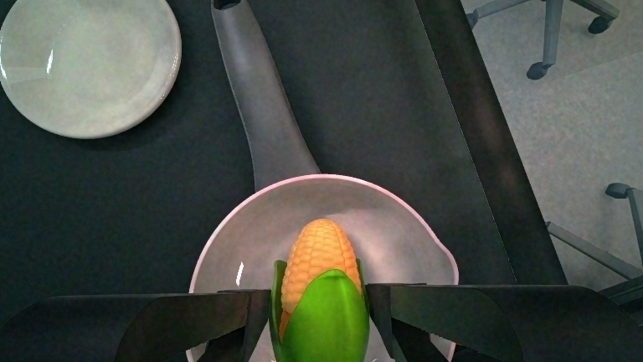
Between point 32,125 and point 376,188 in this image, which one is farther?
point 32,125

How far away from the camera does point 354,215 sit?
0.407ft

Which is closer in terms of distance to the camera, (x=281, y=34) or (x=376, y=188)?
(x=376, y=188)

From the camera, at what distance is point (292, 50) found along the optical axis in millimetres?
135

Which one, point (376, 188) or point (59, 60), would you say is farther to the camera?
point (59, 60)

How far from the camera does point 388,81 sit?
134mm

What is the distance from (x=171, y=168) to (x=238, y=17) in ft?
0.29

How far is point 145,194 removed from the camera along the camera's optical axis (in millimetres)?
128

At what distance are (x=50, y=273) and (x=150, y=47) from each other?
5.53 inches

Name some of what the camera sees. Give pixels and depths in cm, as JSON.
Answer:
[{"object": "toy corn cob", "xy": [301, 322], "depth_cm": 8.0}]

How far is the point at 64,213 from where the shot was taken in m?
0.13

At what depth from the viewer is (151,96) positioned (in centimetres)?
12.2

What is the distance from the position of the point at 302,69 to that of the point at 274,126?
5.8 centimetres

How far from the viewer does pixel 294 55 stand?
0.14 metres

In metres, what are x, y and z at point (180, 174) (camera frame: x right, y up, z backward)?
(-0.082, 0.004, -0.129)

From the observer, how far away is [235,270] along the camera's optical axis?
11.8cm

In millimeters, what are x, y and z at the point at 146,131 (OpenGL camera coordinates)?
(-103, 29, -131)

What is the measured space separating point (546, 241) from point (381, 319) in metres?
0.12
